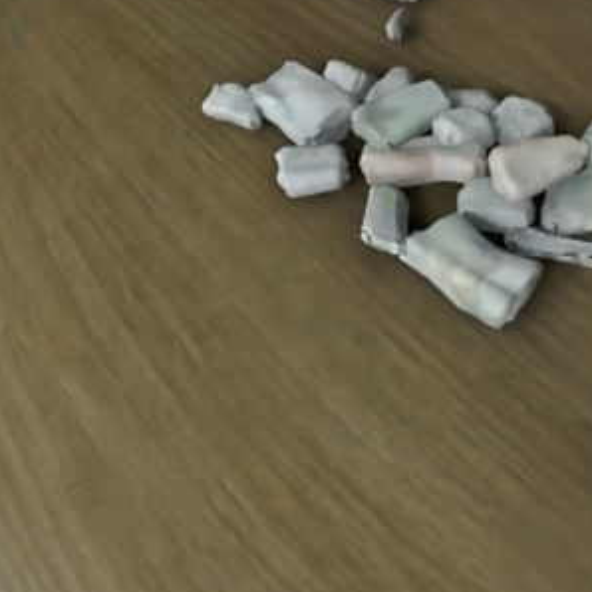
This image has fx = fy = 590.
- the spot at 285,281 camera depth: 15.4 cm
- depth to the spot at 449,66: 16.9 cm
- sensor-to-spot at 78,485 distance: 14.7 cm
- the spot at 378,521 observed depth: 12.3 cm
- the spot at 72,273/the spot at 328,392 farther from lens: The spot at 72,273
